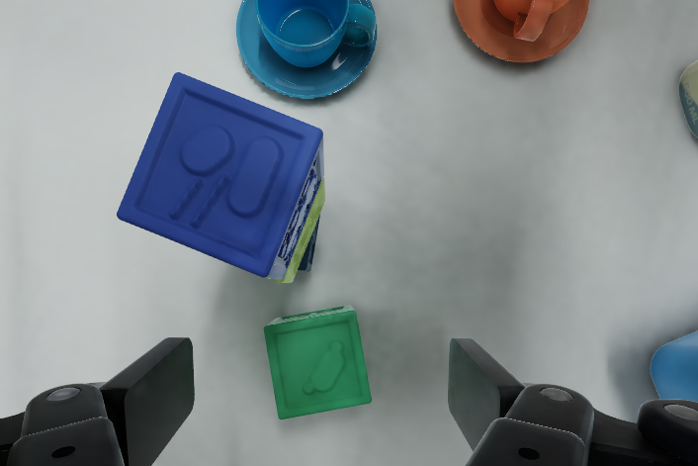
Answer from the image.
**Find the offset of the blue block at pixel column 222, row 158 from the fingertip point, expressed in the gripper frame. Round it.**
left 3 cm, up 6 cm and forward 1 cm

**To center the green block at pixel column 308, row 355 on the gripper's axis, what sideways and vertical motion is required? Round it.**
left 1 cm and down 4 cm

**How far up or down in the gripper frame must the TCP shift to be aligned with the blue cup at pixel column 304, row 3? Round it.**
up 19 cm

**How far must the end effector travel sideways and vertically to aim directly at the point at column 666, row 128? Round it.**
right 24 cm and up 10 cm

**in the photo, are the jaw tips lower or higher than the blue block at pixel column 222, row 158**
lower

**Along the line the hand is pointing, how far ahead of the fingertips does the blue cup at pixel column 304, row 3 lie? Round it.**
about 19 cm

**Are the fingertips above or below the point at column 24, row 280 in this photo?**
below

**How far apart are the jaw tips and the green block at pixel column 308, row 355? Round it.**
about 11 cm

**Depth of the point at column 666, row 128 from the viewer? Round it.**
about 30 cm

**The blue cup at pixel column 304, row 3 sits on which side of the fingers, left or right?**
left

